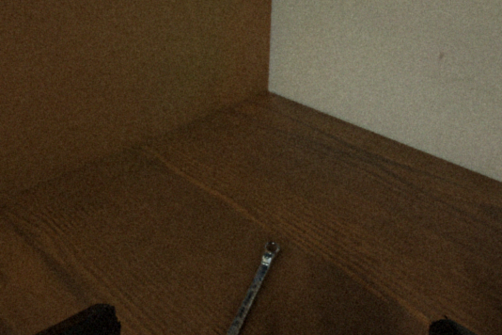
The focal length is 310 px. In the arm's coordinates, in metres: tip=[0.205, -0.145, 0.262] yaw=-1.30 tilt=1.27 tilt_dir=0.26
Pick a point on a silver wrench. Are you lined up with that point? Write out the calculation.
Silver wrench: at (255, 286)
Where the gripper would land if it went straight down: below the image
Offset right in the image: about -0.017 m
Offset up in the image: about 0.146 m
Image right, in the arm's axes = (cos(yaw), sin(yaw)) = (cos(-1.30), sin(-1.30)) = (0.267, -0.964)
Image up, in the arm's axes = (-sin(yaw), cos(yaw)) = (0.964, 0.267)
Move = offset right * image right + offset up * image up = -0.017 * (0.267, -0.964) + 0.146 * (0.964, 0.267) = (0.136, 0.055) m
Target = tip + move = (0.205, -0.145) + (0.136, 0.055) = (0.341, -0.090) m
Distance to move = sqrt(0.136^2 + 0.055^2) = 0.147 m
Lined up (within 0.02 m)? 0.147 >= 0.02, so no
